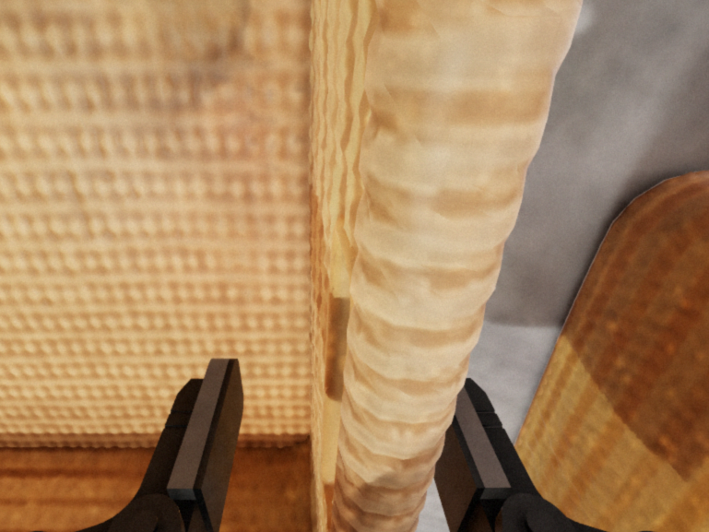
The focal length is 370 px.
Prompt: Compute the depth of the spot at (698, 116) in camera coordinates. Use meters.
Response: 0.160 meters.

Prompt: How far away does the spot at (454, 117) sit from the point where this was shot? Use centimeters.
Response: Roughly 2.7 centimeters from the viewpoint.

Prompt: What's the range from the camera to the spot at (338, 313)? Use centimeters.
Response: Its depth is about 9.1 centimeters.

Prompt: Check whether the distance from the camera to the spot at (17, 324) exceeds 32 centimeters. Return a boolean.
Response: False

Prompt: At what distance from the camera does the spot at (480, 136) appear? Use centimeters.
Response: It's about 2.7 centimeters away.

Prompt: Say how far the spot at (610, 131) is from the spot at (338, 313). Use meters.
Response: roughly 0.138 meters

